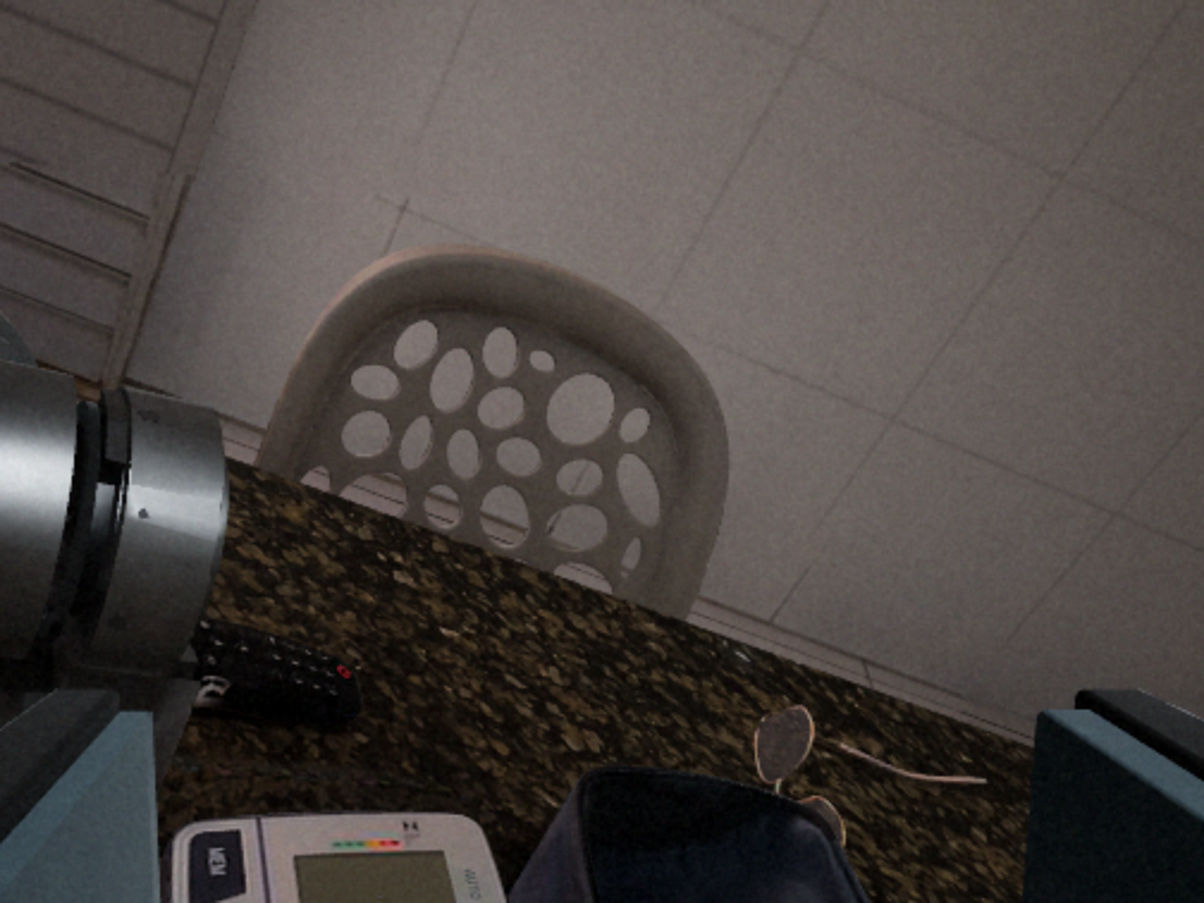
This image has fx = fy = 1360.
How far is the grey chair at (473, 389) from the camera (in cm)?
108.1
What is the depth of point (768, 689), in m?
0.860
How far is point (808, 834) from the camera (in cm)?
63.2
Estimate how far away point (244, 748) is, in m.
0.635
